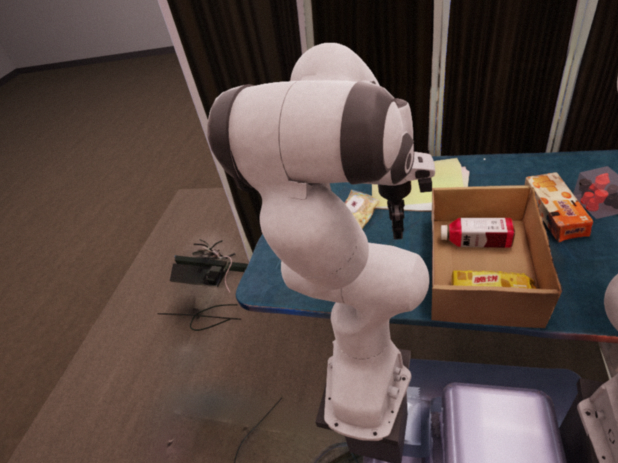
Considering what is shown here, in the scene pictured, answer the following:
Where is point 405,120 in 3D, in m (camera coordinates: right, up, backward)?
(0.188, 0.216, -0.823)

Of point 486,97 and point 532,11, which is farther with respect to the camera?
point 486,97

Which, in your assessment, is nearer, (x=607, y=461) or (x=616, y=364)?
(x=607, y=461)

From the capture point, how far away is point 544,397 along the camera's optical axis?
832 millimetres

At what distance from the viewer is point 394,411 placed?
0.864 m

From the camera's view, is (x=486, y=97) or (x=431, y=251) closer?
(x=431, y=251)

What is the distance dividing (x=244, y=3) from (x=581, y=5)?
44.03 inches

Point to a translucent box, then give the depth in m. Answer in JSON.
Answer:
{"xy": [600, 186], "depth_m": 1.138}

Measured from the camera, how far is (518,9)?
1.422m

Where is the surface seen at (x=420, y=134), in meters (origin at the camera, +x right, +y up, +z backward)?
(0.431, 0.376, -1.640)

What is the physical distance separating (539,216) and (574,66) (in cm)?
83.6

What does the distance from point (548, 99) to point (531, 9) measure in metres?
0.345

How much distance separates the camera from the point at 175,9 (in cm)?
132.5

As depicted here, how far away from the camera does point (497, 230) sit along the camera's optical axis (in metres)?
1.116

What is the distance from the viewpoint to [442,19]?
4.212ft

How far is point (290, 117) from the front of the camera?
415mm

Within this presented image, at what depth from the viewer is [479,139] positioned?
5.690 feet

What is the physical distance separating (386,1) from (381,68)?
0.236 metres

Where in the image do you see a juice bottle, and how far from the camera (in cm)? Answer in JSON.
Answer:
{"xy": [489, 236], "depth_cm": 112.6}
